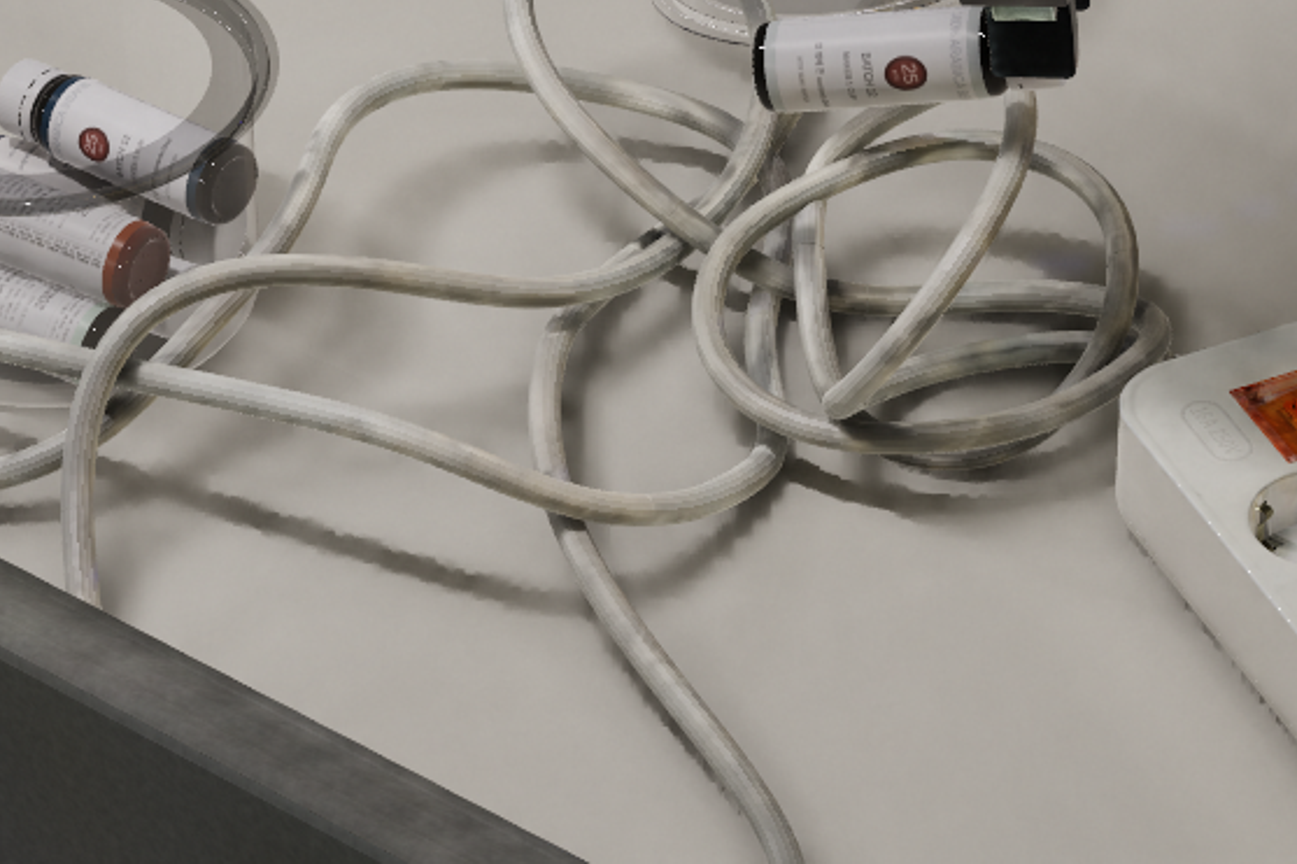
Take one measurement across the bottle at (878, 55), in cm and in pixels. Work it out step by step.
True span ≈ 2.4 cm
Edges: (875, 11), (882, 106)
Span in the image = √((882 − 875)² + (106 − 11)²) = 95 px
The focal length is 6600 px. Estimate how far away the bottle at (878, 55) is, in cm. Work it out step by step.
Depth = focal length × true span / span in the image = 6600 × 2.4 / 95 = 166.7 cm
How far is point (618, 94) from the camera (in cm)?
183.2
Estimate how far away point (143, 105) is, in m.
1.794
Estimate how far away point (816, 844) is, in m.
1.614
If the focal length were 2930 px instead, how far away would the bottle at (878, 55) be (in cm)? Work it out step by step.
Depth = focal length × true span / span in the image = 2930 × 2.4 / 95 = 74.0 cm
